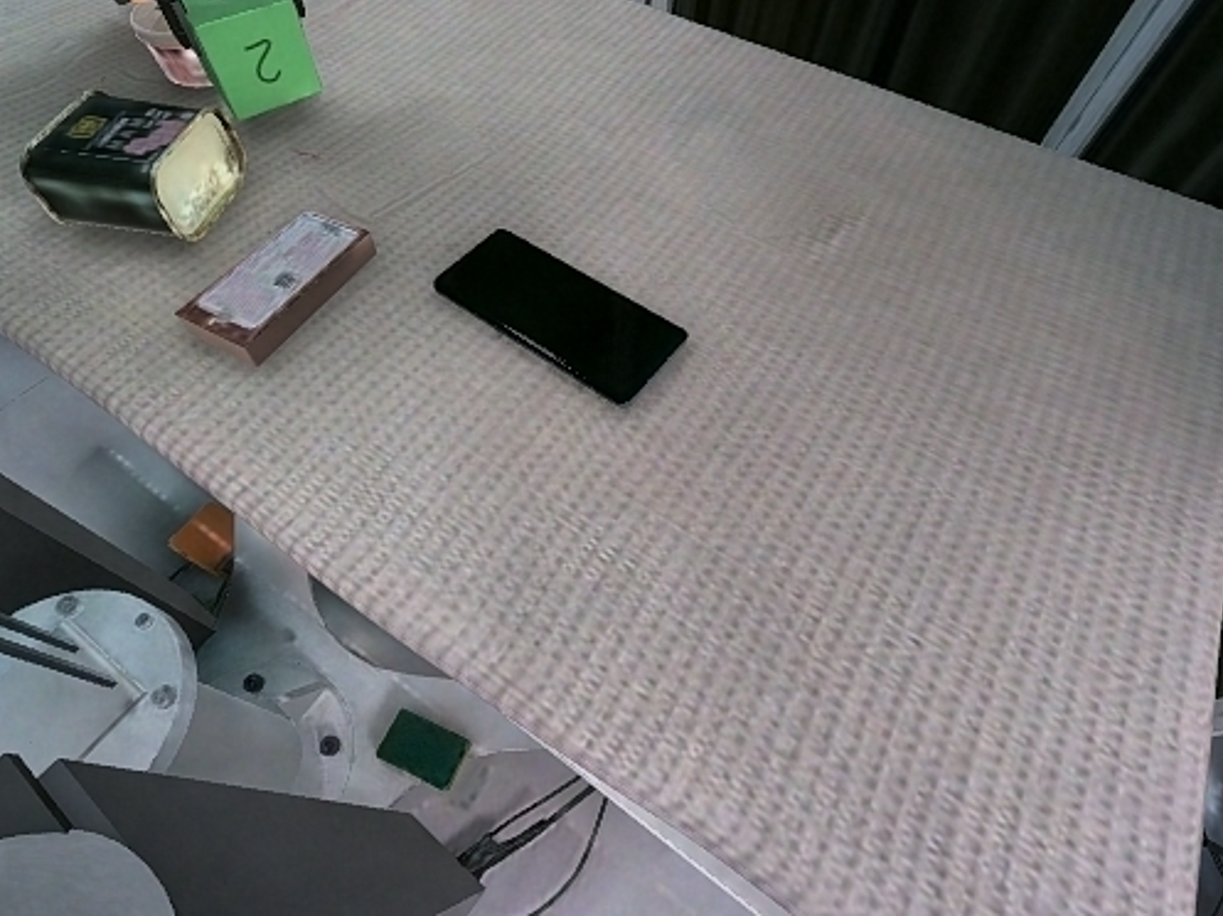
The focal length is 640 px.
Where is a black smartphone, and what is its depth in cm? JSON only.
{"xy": [500, 279], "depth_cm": 43.5}
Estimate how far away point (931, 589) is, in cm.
33.8
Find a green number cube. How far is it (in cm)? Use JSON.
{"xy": [252, 70], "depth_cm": 47.3}
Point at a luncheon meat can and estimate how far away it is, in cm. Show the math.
Location: (168, 163)
Endpoints: (125, 228), (141, 100)
Size in pixels = sqrt((141 - 125)**2 + (228 - 100)**2) = 129 px
True size ~ 9.2 cm
Depth = focal length * true size / size in pixels = 640 * 9.2 / 129 = 45.6 cm
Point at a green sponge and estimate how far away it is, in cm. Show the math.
Location: (431, 759)
Endpoints: (387, 731), (459, 767)
Size in pixels = sqrt((459 - 387)**2 + (767 - 731)**2) = 80 px
True size ~ 10.4 cm
Depth = focal length * true size / size in pixels = 640 * 10.4 / 80 = 83.2 cm
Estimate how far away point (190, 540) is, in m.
1.038
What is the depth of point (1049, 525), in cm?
36.0
